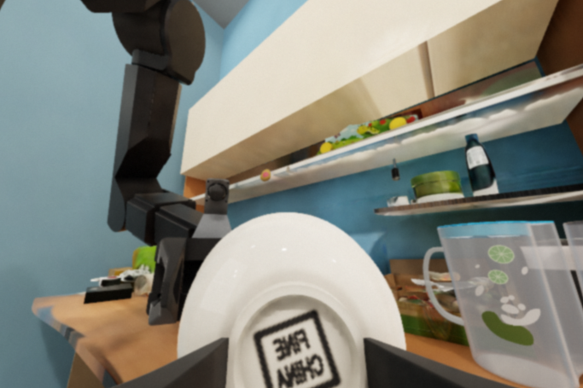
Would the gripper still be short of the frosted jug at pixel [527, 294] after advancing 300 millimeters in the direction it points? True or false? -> false
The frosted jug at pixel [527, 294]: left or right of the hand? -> right
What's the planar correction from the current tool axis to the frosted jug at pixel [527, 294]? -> right 312 millimeters; down 60 millimeters
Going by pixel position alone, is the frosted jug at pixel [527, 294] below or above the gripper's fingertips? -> above
